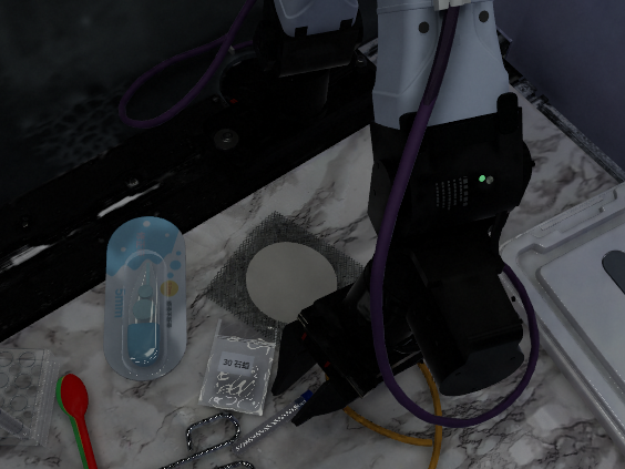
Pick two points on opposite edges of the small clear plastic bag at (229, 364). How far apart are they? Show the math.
Real size ≈ 5.7 cm
Opposite edges: (208, 360), (270, 372)
Size in pixels = sqrt((270 - 208)^2 + (372 - 360)^2) = 63 px
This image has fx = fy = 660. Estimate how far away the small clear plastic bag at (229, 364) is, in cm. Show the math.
Depth = focal length * real size / size in pixels = 660 * 5.7 / 63 = 59.7 cm
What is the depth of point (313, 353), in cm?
49.5
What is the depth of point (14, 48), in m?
0.73
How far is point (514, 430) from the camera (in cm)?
58.8
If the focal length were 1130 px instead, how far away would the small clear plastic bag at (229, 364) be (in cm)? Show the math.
Depth = focal length * real size / size in pixels = 1130 * 5.7 / 63 = 102.2 cm
